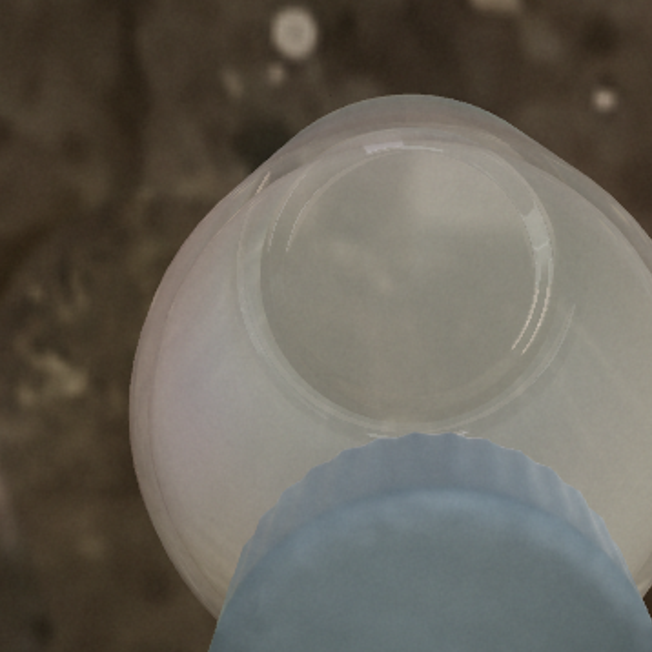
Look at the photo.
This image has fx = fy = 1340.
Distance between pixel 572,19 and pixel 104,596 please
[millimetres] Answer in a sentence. Taking depth into account, pixel 572,19 and pixel 104,596 are 148 mm apart.
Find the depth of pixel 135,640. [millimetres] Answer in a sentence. The distance between the camera and pixel 135,640 comes out to 278 mm.
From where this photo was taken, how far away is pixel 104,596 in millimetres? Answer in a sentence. Pixel 104,596 is at a depth of 277 mm.
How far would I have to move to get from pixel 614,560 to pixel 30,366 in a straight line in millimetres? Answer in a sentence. The segment joining pixel 614,560 and pixel 30,366 has a length of 196 mm.
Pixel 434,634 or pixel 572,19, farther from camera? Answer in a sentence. Between pixel 434,634 and pixel 572,19, the more distant from the lens is pixel 572,19.
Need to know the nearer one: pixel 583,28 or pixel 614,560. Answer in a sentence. Of pixel 583,28 and pixel 614,560, nearest the camera position is pixel 614,560.
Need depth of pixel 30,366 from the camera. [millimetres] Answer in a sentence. Pixel 30,366 appears at a camera distance of 268 mm.
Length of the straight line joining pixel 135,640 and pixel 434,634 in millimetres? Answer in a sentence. Between pixel 135,640 and pixel 434,634, the distance is 203 mm.
